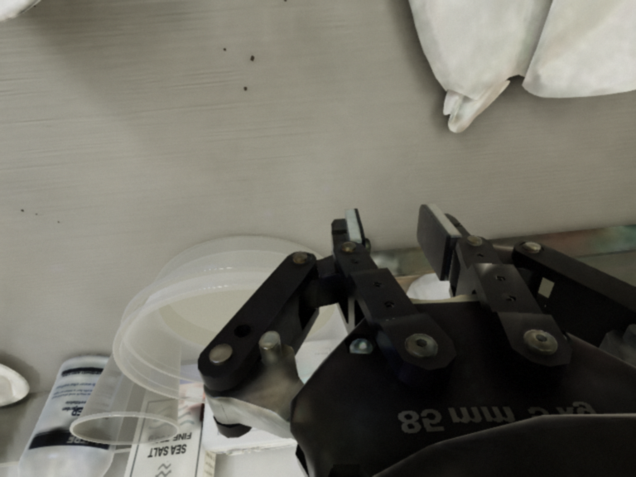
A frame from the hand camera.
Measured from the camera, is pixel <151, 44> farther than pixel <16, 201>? No.
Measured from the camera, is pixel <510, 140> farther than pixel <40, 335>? No.
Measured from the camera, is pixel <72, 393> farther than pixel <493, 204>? Yes.
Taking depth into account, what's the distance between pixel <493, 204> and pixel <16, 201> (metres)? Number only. 0.44
